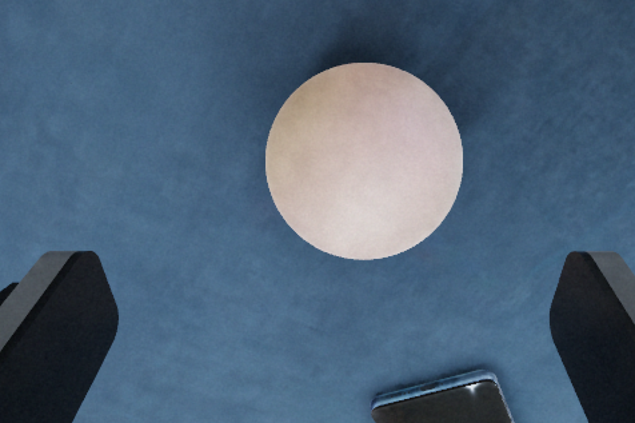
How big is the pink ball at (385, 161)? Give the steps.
Actual size ≈ 5.8 cm
Opposite edges: (265, 161), (462, 161)
Size in the image = 462 - 265 = 197 px
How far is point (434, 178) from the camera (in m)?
0.129
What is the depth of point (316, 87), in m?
0.135
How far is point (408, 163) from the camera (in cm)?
12.4
